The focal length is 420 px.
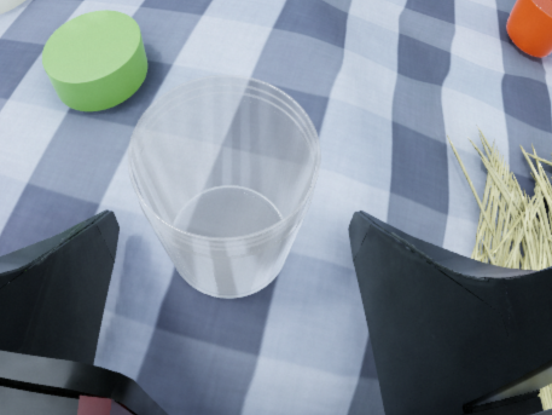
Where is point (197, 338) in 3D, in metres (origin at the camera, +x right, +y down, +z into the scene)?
(-0.028, 0.048, 0.148)

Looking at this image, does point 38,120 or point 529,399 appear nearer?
point 529,399

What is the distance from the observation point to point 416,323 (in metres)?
0.101

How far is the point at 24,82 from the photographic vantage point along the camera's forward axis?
0.618 ft

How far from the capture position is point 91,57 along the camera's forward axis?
0.170 metres

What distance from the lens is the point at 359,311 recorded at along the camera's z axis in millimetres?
159

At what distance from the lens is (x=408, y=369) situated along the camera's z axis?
105 mm

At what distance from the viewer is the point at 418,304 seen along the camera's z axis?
10.0cm

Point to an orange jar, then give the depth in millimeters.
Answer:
(535, 23), 240 millimeters

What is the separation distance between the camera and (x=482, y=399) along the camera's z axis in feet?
0.234

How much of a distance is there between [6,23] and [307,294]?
23.3 centimetres

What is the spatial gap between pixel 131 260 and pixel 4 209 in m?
0.066

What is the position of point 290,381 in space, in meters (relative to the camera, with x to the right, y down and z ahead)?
(0.006, 0.063, 0.145)

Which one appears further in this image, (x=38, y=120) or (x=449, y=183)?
(x=449, y=183)

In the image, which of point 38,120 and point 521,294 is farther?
point 38,120

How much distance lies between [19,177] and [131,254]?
6.7cm

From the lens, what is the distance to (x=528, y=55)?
272 millimetres

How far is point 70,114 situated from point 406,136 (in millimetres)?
168

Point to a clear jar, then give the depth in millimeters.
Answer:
(225, 150), 147 millimeters
